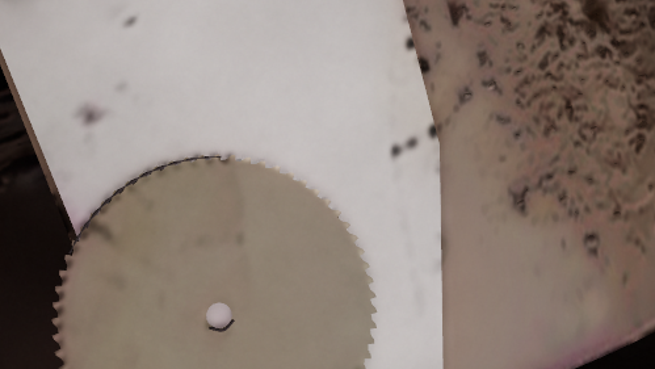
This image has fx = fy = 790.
- Estimate depth: the circular saw blade at pixel (135, 242).
- Approximately 733 millimeters.
- Where along the depth axis is the spot at (641, 185), counting from the camera?
- Approximately 815 millimeters.
- How far is the spot at (557, 221) from the thin pale board at pixel (141, 46)?
- Approximately 447 millimeters.
- Please determine how far apart the circular saw blade at pixel (135, 242) and the spot at (601, 339) are.
- Approximately 477 millimeters.
- Is the thin pale board at pixel (141, 46) more than 400 millimeters from where the picture was taken? Yes or no?
- Yes.
- What distance separates the spot at (105, 314) from the camera?
- Approximately 725 millimeters.
